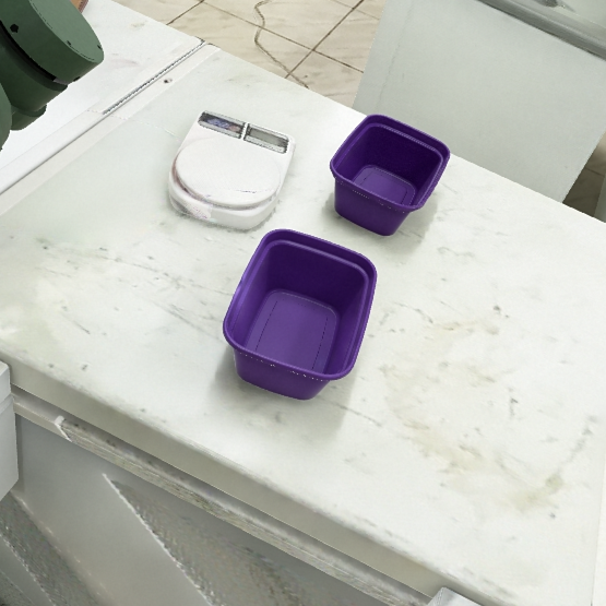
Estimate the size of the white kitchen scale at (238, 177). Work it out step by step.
Actual size ≈ 12.8 cm
Edges: (175, 156), (281, 188)
Size in pixels = √((281 − 175)² + (188 − 156)²) = 111 px
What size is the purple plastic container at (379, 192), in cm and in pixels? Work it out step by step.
Actual size ≈ 12.5 cm
Edges: (336, 151), (428, 198)
Size in pixels = √((428 − 336)² + (198 − 151)²) = 103 px
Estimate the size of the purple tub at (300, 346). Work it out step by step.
Actual size ≈ 16.6 cm
Edges: (272, 393), (323, 239)
Size in pixels = √((323 − 272)² + (393 − 239)²) = 162 px
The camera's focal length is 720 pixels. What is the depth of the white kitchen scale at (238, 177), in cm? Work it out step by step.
Distance from the camera = focal length × actual size ÷ size in pixels = 720 × 12.8 ÷ 111 = 83.0 cm
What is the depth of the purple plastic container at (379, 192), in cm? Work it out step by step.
Distance from the camera = focal length × actual size ÷ size in pixels = 720 × 12.5 ÷ 103 = 87.4 cm
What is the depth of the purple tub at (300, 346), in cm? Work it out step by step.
Distance from the camera = focal length × actual size ÷ size in pixels = 720 × 16.6 ÷ 162 = 73.8 cm
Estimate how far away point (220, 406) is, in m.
0.66
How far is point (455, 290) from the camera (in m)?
0.86
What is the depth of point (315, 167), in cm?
95.6
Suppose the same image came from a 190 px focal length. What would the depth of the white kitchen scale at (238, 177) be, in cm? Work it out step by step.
Distance from the camera = focal length × actual size ÷ size in pixels = 190 × 12.8 ÷ 111 = 21.9 cm
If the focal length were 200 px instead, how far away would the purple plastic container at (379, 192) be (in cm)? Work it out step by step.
Distance from the camera = focal length × actual size ÷ size in pixels = 200 × 12.5 ÷ 103 = 24.3 cm
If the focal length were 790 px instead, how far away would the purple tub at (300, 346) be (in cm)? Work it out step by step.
Distance from the camera = focal length × actual size ÷ size in pixels = 790 × 16.6 ÷ 162 = 81.0 cm
